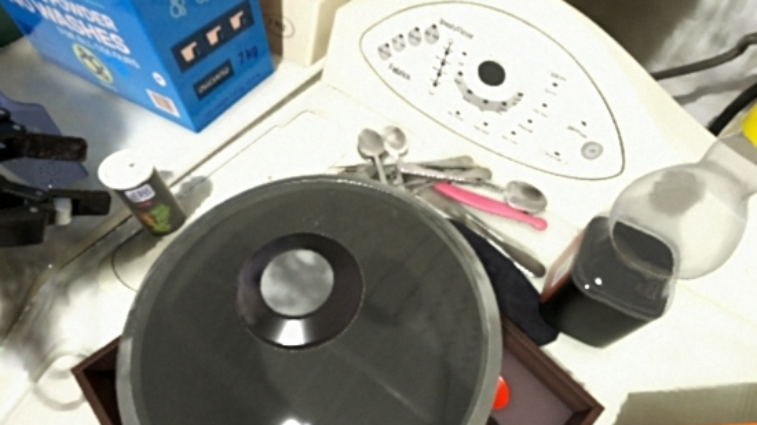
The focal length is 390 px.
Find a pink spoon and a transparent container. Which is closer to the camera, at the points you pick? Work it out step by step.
Pink spoon: at (540, 222), depth ≈ 45.1 cm
Transparent container: at (647, 241), depth ≈ 26.6 cm
Compare the depths: 26.6 < 45.1
Closer: transparent container
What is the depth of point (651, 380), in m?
0.380
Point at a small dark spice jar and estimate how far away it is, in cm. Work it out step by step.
Location: (128, 178)
Edge pixels: (126, 208), (162, 176)
Size in pixels = sqrt((162 - 126)^2 + (208 - 176)^2) = 48 px
Actual size ≈ 4.4 cm
Depth = focal length * actual size / size in pixels = 390 * 4.4 / 48 = 35.8 cm
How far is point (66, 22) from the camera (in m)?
0.444
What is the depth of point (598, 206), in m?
0.450
